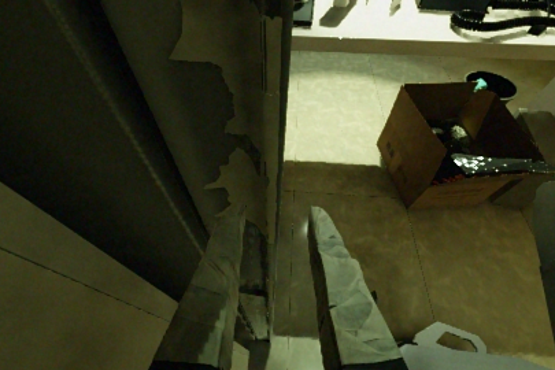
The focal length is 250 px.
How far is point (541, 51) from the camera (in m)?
0.65
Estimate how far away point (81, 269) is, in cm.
12.0
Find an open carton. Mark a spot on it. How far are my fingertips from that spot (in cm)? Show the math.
Where the fingertips would meet: pixel (275, 217), depth ≈ 12.3 cm
Open carton: pixel (496, 143), depth ≈ 122.1 cm
Forward = object depth − fingertip depth = 122.1 − 12.3 = 109.8 cm
Right of the fingertips ≈ 107.6 cm
Down from the fingertips ≈ -27.0 cm
Straight-line distance = √(forward² + right² + down²) = √(109.8² + 107.6² + (-27.0)²) = 156.1 cm
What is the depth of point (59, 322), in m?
0.11
